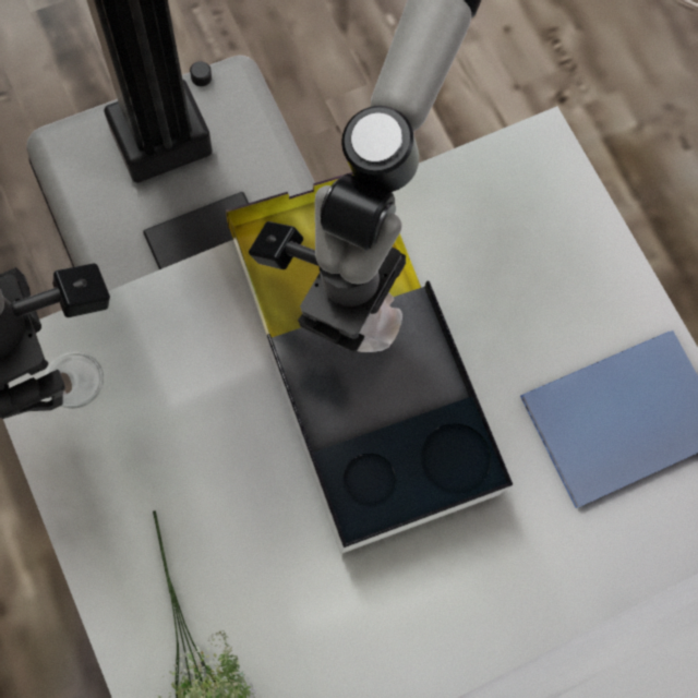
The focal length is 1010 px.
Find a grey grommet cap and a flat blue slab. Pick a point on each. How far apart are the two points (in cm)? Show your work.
Grey grommet cap: at (84, 374), depth ~ 119.9 cm
Flat blue slab: at (654, 377), depth ~ 122.8 cm
Difference across the image ~ 68.4 cm
Depth difference = 122.8 - 119.9 = 2.9 cm
Total distance = sqrt(difference across the image**2 + depth difference**2) = sqrt(68.4**2 + 2.9**2) = 68.5 cm
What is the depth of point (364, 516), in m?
1.10
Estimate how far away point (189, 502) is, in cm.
116.5
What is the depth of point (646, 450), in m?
1.20
